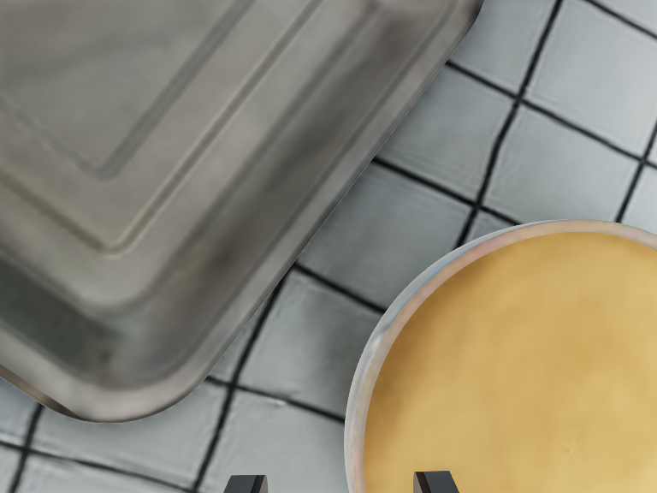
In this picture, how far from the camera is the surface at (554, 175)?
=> 248 mm
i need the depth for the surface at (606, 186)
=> 251 mm
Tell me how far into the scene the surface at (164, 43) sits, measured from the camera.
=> 219 mm
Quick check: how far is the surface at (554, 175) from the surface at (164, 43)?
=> 128 mm
